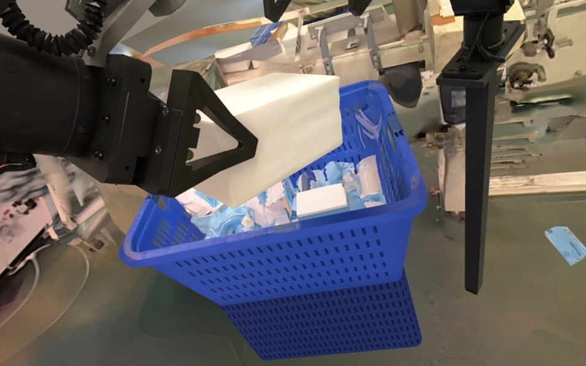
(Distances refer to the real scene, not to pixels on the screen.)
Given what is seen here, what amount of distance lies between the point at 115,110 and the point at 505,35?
0.70 m

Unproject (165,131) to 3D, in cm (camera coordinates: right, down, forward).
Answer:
(-6.5, -2.7, 17.1)

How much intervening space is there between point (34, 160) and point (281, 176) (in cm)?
16.1

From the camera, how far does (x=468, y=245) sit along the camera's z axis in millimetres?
1009

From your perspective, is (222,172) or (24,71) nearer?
(24,71)

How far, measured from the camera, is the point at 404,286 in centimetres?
91.1

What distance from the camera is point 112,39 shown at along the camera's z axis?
6.92 inches

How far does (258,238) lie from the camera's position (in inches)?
26.65

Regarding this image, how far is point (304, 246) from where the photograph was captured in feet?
2.41

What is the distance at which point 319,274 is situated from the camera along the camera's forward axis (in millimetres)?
848

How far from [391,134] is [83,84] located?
72.4 centimetres

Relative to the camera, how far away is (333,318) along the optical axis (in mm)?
1018

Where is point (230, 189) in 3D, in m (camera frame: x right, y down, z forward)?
(-0.045, 0.004, 0.239)

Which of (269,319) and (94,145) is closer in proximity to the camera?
(94,145)

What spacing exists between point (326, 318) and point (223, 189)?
2.931 feet

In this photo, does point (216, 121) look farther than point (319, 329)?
No

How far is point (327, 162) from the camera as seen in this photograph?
1128mm
